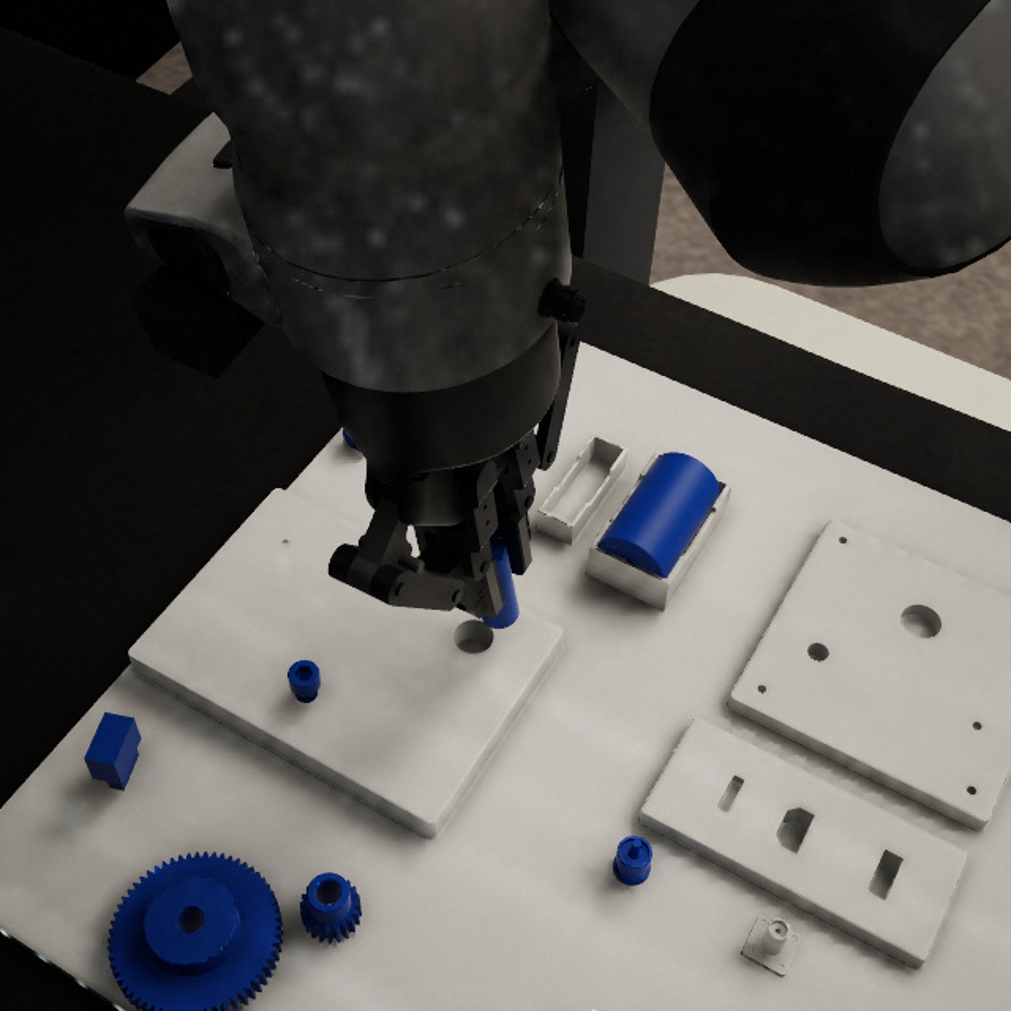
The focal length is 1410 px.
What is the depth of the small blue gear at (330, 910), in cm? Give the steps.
Real span ≈ 2.8 cm
Edge pixels: (330, 871), (330, 944)
Apparent span = 944 - 871 = 73 px
Distance from the camera = focal length * real span / apparent span = 1410 * 2.8 / 73 = 54.1 cm
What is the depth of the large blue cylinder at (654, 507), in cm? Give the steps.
Real span ≈ 3.3 cm
Edge pixels: (632, 493), (694, 534)
Apparent span = sqrt((694 - 632)^2 + (534 - 493)^2) = 74 px
Distance from the camera = focal length * real span / apparent span = 1410 * 3.3 / 74 = 62.9 cm
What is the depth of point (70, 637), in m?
0.61
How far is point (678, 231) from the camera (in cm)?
201.0
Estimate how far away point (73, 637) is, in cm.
60.9
